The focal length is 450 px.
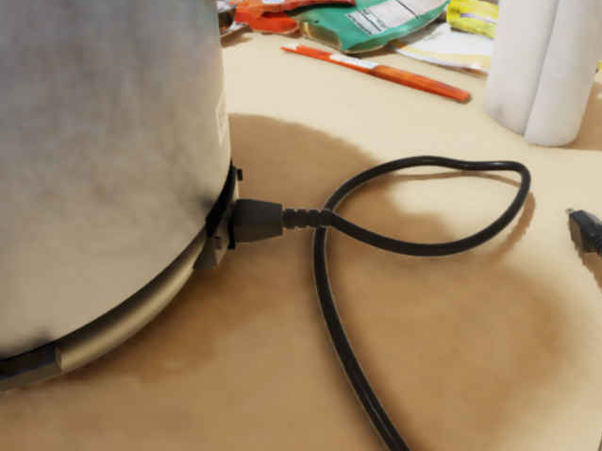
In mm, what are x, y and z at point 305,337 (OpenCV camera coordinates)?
(3, 54, 216)

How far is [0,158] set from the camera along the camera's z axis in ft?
0.348

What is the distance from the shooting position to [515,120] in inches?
14.65

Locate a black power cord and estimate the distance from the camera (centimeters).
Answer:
(586,232), 24.0 centimeters

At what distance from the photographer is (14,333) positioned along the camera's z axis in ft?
0.454

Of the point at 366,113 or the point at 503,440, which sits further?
the point at 366,113

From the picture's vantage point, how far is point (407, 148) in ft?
1.149

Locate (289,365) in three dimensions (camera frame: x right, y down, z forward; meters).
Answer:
(-0.005, 0.065, 0.204)

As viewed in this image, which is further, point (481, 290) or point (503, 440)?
point (481, 290)

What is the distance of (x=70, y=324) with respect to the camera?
0.500ft

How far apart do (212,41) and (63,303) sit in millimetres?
123

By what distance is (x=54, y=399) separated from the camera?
0.180 meters

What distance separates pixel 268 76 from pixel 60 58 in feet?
1.200

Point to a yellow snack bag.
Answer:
(478,23)

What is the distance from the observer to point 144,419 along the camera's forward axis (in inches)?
7.02

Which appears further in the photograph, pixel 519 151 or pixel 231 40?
pixel 231 40

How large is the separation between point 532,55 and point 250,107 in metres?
0.254

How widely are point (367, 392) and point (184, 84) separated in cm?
14.5

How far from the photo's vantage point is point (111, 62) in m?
0.122
